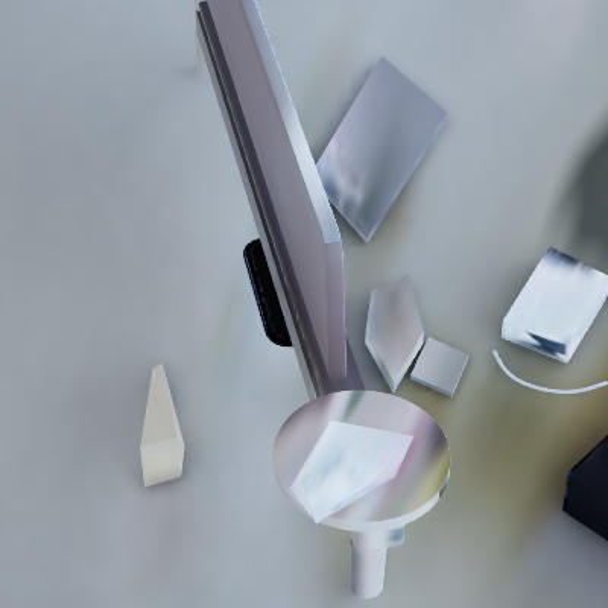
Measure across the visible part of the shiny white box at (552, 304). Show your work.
Actual size ≈ 9.5 cm
Opposite edges: (522, 287), (588, 326)
Size in pixels = √((588 − 522)² + (326 − 287)²) = 77 px
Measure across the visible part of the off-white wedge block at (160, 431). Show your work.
Actual size ≈ 13.9 cm
Opposite edges: (154, 367), (165, 481)
Size in pixels = √((165 − 154)² + (481 − 367)²) = 115 px
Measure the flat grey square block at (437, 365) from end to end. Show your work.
Actual size ≈ 5.8 cm
Opposite edges: (418, 357), (460, 375)
Size in pixels = √((460 − 418)² + (375 − 357)²) = 46 px
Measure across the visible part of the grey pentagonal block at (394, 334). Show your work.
Actual size ≈ 7.4 cm
Opposite edges: (364, 342), (422, 327)
Size in pixels = √((422 − 364)² + (342 − 327)²) = 60 px
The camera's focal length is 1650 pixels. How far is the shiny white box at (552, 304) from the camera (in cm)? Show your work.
Distance = focal length × actual size / size in pixels = 1650 × 9.5 / 77 = 203.6 cm
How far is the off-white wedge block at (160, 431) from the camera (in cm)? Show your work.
Distance = focal length × actual size / size in pixels = 1650 × 13.9 / 115 = 199.4 cm
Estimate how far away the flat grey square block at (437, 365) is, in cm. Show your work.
Distance = focal length × actual size / size in pixels = 1650 × 5.8 / 46 = 208.0 cm
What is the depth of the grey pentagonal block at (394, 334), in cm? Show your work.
Distance = focal length × actual size / size in pixels = 1650 × 7.4 / 60 = 203.5 cm
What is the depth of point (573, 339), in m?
2.013
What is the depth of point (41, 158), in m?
2.402
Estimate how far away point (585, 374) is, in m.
2.009
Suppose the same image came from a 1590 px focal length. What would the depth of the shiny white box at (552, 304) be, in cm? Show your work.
Distance = focal length × actual size / size in pixels = 1590 × 9.5 / 77 = 196.2 cm
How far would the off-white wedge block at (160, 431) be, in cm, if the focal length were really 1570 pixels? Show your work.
Distance = focal length × actual size / size in pixels = 1570 × 13.9 / 115 = 189.8 cm
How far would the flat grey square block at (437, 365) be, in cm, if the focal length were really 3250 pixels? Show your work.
Distance = focal length × actual size / size in pixels = 3250 × 5.8 / 46 = 409.8 cm
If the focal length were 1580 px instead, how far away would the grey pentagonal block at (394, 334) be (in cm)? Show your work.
Distance = focal length × actual size / size in pixels = 1580 × 7.4 / 60 = 194.9 cm
